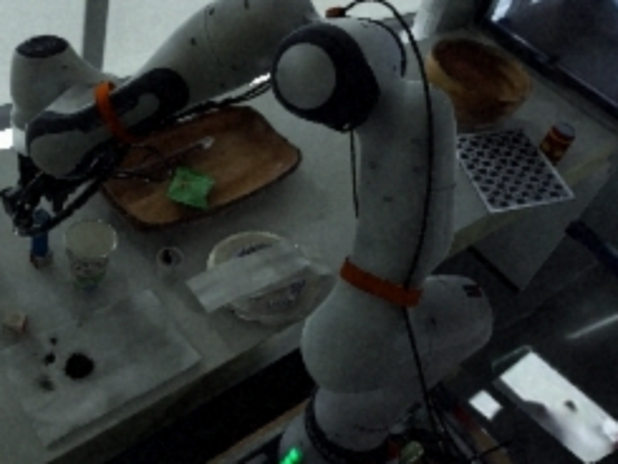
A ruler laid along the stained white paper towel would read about 0.3m.
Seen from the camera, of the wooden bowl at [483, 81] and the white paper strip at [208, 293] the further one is the wooden bowl.
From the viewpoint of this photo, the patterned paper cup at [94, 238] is 1.2m away.
